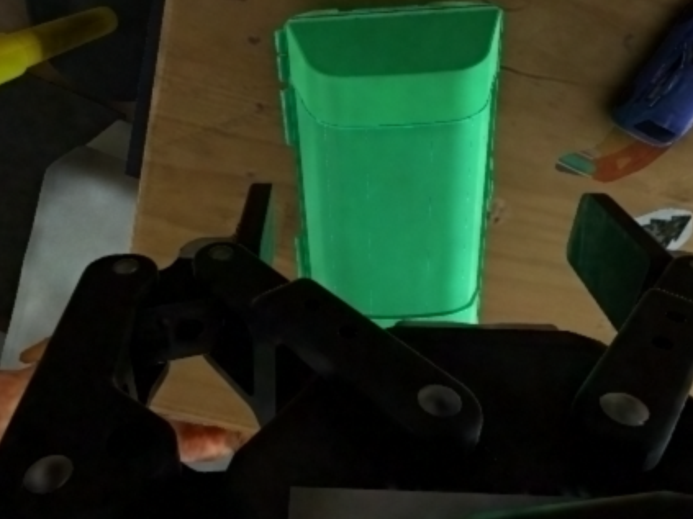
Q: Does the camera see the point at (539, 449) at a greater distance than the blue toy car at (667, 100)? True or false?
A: False
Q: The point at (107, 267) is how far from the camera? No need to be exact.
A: Roughly 0.11 m.
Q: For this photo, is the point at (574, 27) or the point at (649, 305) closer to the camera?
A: The point at (649, 305), it seems.
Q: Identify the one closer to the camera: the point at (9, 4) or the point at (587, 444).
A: I'd say the point at (587, 444).
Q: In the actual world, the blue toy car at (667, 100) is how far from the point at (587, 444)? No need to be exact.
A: About 0.23 m apart.
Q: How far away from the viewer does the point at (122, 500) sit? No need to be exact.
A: I'd say 0.07 m.
